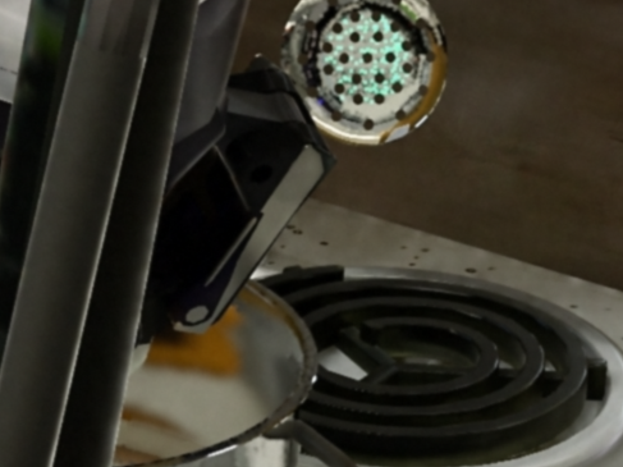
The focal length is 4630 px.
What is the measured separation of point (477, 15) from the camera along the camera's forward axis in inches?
50.65

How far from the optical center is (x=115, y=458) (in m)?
1.124

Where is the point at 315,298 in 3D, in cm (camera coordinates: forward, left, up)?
(123.5, -0.1, -1.7)

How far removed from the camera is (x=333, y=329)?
4.026 feet

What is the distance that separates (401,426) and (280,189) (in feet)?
0.495

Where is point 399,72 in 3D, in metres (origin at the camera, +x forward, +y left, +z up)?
(1.235, -0.024, 0.043)

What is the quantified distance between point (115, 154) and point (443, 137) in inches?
39.34

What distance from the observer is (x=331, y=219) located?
1.323 m

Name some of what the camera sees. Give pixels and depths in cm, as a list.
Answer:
- hanging utensil (392, 129): 123.5 cm

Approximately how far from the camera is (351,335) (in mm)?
1226

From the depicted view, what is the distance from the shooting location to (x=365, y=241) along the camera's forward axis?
1.311 meters

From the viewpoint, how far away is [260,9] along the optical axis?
1.325m

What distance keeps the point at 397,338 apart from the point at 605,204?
0.092m

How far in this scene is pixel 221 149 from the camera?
1.036 m
